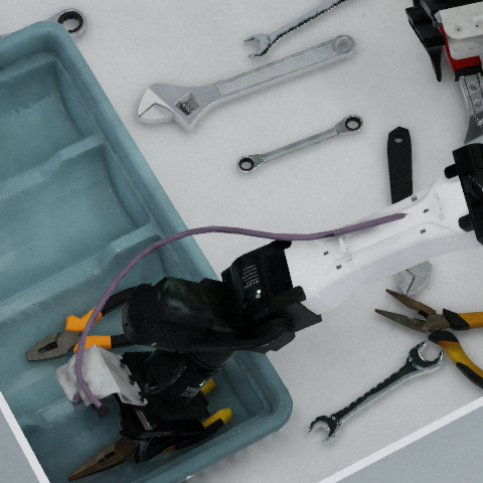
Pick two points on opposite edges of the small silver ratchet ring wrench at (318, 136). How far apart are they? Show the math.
Actual span ≈ 14.3 cm
Opposite edges: (237, 168), (363, 120)
Span in pixels = sqrt((363 - 237)^2 + (168 - 120)^2) = 135 px
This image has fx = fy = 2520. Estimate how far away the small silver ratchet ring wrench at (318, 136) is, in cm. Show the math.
Distance = focal length * actual span / span in pixels = 2520 * 14.3 / 135 = 266.9 cm
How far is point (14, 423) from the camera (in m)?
1.503
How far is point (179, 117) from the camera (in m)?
2.642
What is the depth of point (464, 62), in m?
2.673
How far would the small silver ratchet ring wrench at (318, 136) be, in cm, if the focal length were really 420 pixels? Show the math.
Distance = focal length * actual span / span in pixels = 420 * 14.3 / 135 = 44.5 cm
